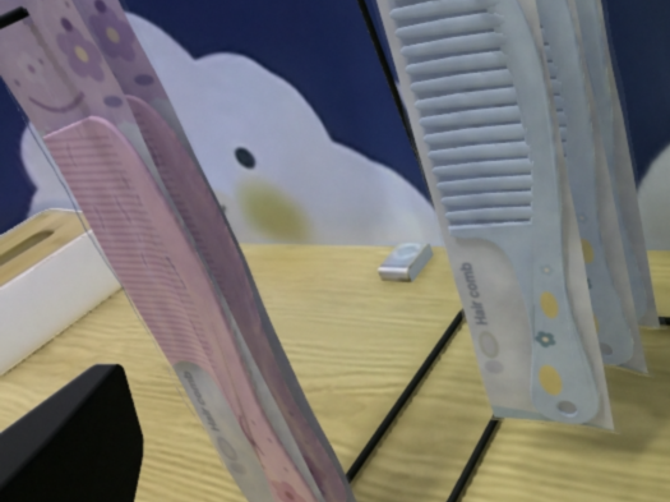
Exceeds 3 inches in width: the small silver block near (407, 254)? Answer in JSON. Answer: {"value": false}
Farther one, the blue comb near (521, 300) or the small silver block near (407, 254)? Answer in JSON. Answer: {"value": "small silver block"}
